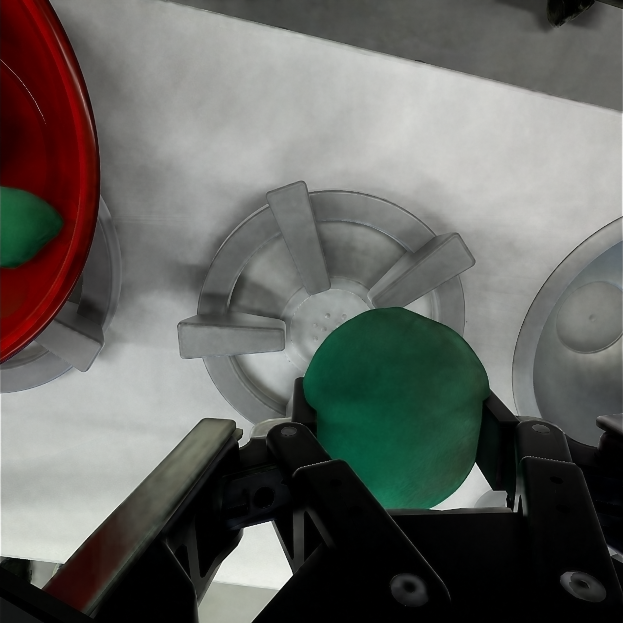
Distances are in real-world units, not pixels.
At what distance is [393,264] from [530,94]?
0.316ft

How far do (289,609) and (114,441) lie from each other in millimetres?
209

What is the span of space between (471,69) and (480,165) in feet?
1.545

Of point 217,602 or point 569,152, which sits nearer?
point 569,152

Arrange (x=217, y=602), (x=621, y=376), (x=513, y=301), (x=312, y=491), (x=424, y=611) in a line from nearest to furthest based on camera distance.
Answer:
(x=424, y=611), (x=312, y=491), (x=513, y=301), (x=621, y=376), (x=217, y=602)

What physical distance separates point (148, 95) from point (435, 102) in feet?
0.414

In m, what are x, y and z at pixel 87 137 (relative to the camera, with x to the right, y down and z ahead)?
(-0.064, -0.050, 0.134)

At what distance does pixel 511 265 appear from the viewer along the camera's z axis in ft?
0.765

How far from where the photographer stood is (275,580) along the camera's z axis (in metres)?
0.287

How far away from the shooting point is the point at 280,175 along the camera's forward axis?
216mm

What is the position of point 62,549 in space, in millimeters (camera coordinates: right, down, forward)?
(-146, 139, 273)

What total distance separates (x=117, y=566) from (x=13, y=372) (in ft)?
0.626

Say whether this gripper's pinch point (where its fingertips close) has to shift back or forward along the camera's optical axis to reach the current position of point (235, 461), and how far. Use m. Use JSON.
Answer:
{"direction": "back", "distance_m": 0.058}

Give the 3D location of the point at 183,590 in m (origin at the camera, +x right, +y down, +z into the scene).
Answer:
(-0.020, 0.043, 0.073)

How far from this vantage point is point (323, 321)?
22.3cm

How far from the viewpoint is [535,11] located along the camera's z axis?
1.918ft

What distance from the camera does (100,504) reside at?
0.265 meters

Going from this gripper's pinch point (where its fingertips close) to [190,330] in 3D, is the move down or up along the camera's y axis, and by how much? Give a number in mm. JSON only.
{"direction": "up", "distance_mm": 23}

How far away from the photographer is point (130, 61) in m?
0.199

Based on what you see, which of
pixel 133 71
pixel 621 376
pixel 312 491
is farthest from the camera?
pixel 621 376

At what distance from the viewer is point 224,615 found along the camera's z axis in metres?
0.857

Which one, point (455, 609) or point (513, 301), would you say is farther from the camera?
point (513, 301)

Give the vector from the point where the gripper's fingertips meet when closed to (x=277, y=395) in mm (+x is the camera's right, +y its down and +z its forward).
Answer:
(-44, 12, 74)

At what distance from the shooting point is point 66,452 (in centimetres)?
25.4

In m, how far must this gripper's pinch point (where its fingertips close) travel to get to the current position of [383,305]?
0.052

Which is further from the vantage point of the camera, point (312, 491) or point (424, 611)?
point (312, 491)

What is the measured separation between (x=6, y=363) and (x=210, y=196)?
0.131 metres
